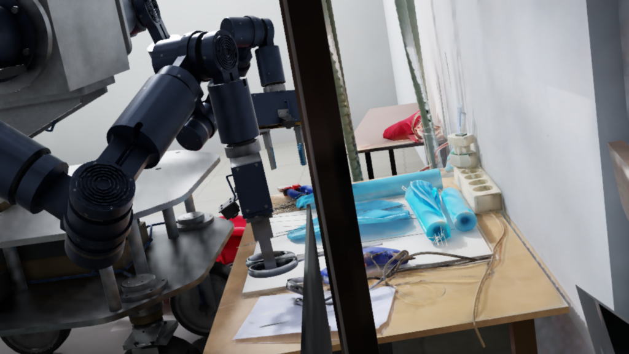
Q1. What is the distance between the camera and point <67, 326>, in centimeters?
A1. ~116 cm.

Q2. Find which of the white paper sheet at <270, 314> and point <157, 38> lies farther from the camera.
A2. Point <157, 38>.

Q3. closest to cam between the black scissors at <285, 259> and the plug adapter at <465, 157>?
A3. The black scissors.

